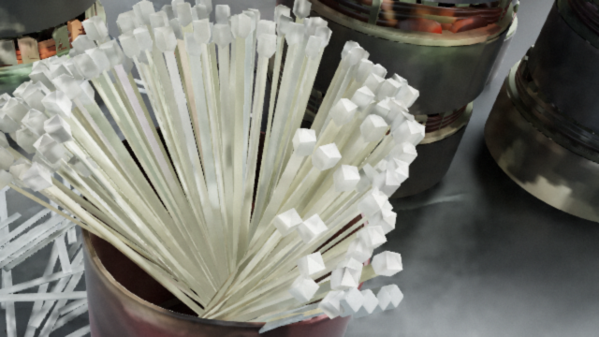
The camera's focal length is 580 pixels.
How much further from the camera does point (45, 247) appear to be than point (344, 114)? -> 133 millimeters
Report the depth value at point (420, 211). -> 326 millimeters
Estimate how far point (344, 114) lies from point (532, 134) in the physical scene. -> 224 millimeters
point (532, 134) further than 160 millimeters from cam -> Yes
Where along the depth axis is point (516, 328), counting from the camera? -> 275 millimeters
